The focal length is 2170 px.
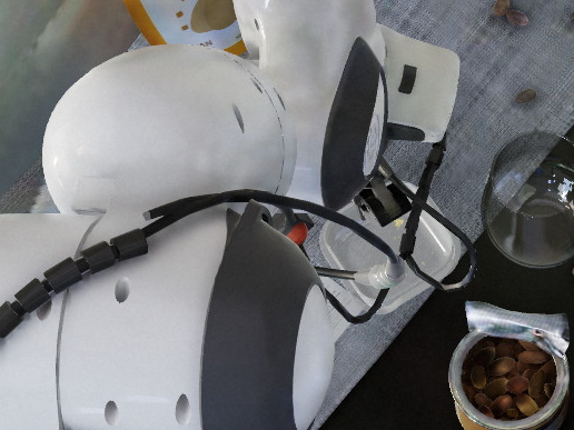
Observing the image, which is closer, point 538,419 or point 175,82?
point 175,82

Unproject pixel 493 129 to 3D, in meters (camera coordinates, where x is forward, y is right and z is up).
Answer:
(1.687, 0.160, 0.067)

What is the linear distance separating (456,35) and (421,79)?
0.280 m

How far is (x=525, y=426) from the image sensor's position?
1.536 metres

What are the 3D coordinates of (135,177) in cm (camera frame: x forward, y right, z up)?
(100.6, -7.1, 1.8)

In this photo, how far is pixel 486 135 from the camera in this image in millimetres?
1686

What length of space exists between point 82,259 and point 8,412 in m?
0.077

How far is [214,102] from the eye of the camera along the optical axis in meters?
1.029

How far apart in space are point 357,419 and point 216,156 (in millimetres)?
630

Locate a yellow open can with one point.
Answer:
(488,325)

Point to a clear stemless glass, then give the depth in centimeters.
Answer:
[554, 206], 165.1 centimeters

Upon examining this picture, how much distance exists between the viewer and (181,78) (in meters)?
1.024

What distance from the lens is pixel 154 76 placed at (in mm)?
1019

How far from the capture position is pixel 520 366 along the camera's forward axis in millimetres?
1581

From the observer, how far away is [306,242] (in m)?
1.674

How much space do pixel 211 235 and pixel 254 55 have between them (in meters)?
0.434

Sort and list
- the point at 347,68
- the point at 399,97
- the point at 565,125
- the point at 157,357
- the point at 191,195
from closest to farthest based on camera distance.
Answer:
the point at 157,357, the point at 191,195, the point at 347,68, the point at 399,97, the point at 565,125

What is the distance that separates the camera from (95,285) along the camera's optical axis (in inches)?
37.48
